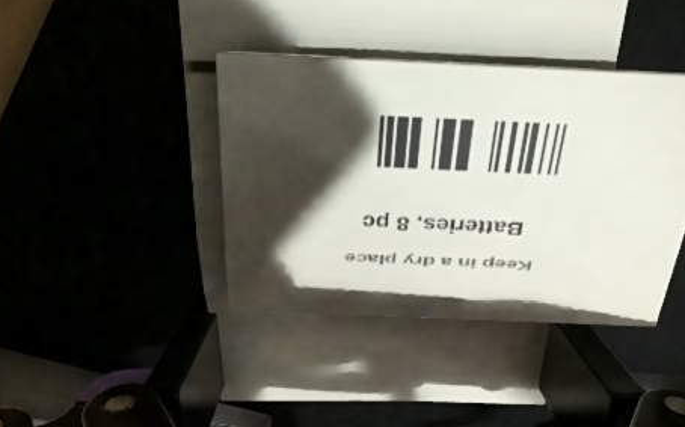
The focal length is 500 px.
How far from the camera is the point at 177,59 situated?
139 millimetres

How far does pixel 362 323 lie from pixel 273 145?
5.0 cm

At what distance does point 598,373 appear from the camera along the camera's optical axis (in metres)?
0.095

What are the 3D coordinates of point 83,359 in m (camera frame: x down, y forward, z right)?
(0.050, 0.170, -0.089)

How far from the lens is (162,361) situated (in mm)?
98

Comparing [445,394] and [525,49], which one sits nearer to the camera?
[525,49]

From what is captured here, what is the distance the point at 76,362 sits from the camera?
17.0cm

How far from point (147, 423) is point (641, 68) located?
146 millimetres

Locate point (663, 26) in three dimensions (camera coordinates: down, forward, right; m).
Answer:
(-0.049, 0.134, 0.084)

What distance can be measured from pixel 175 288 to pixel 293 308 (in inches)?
2.97

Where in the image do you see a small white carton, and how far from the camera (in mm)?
[317, 216], 93 mm

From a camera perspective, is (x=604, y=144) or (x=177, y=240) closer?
(x=604, y=144)

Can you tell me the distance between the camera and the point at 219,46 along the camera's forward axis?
0.099 metres

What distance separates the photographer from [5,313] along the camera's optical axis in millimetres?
164

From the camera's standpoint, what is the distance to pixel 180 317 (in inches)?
6.45

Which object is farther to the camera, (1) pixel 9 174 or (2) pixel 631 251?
(1) pixel 9 174

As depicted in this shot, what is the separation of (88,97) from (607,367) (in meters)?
0.145

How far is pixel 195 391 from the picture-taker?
10.0 centimetres
